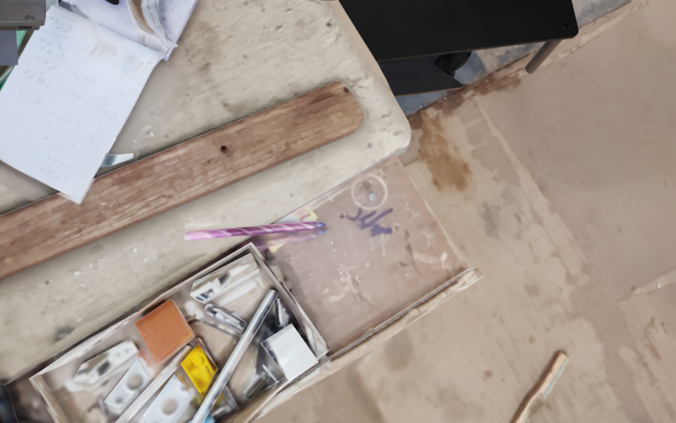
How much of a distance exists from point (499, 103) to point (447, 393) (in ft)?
1.944

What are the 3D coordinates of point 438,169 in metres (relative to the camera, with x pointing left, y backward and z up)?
(-0.202, -1.549, 0.084)

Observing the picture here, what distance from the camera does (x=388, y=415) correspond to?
1443 mm

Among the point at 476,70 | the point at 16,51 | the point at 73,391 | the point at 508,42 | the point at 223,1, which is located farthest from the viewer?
the point at 476,70

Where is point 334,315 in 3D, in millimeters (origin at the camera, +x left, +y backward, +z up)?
(3, -673, -91)

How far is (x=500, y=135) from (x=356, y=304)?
0.981 meters

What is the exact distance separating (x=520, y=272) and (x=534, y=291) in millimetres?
46

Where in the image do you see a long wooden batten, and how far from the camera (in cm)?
(132, 193), 65.6 cm

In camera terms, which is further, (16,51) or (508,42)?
(508,42)

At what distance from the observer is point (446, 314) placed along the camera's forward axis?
4.892 feet

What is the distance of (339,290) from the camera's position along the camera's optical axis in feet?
2.224

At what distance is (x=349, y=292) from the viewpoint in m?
0.678

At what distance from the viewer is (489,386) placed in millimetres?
1470

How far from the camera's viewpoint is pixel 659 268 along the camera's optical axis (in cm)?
154.6

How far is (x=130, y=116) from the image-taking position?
0.683 meters

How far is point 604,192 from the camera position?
1569 millimetres

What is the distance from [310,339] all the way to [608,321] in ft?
3.359

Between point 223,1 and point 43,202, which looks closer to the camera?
point 43,202
